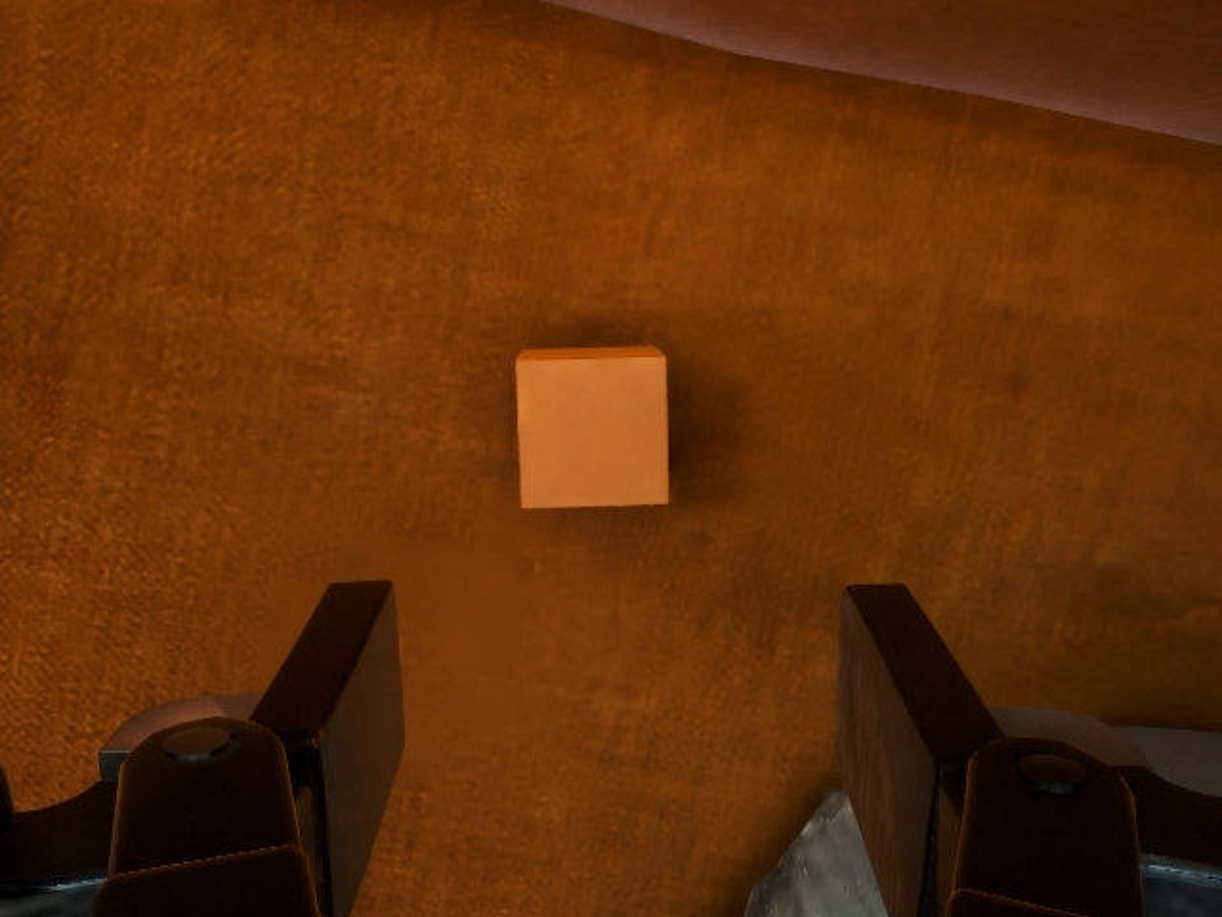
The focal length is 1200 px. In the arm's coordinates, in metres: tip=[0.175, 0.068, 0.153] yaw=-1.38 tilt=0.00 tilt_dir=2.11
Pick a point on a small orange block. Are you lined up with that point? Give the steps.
Small orange block: at (594, 453)
Spot straight below the gripper: (619, 484)
Gap right in the picture ≈ -0.004 m
Gap up in the picture ≈ 0.005 m
Picture right, in the arm's axes = (cos(yaw), sin(yaw)) = (cos(-1.38), sin(-1.38)) = (0.190, -0.982)
Picture up, in the arm's axes = (-sin(yaw), cos(yaw)) = (0.982, 0.190)
Move = gap right × picture right + gap up × picture up = -0.004 × (0.190, -0.982) + 0.005 × (0.982, 0.190) = (0.004, 0.005) m
New position = tip + move = (0.175, 0.068) + (0.004, 0.005) = (0.179, 0.073) m
Length of the move = √(0.004² + 0.005²) = 0.006 m
Lined up (within 0.02 m)? 0.006 < 0.02, so yes
